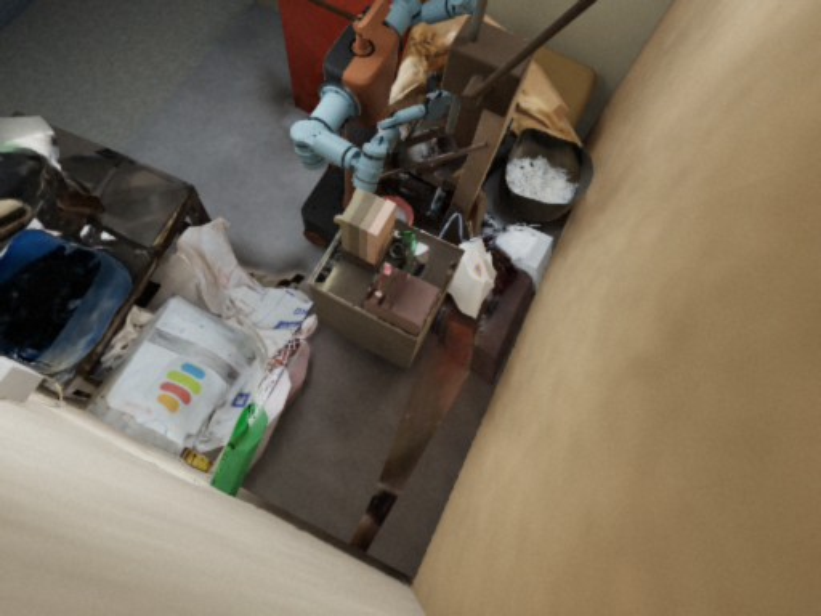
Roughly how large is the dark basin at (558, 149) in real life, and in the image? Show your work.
True size ≈ 37.9 cm
Edges: (503, 163), (584, 192)
Size in the image = sqrt((584 - 503)^2 + (192 - 163)^2) = 86 px
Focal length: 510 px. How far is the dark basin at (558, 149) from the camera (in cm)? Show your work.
Depth = focal length * true size / size in the image = 510 * 37.9 / 86 = 224.8 cm
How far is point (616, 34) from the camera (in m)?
2.614
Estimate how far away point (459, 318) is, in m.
2.003
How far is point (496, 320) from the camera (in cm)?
200.5
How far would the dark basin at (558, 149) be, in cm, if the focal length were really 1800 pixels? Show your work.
Depth = focal length * true size / size in the image = 1800 * 37.9 / 86 = 793.3 cm
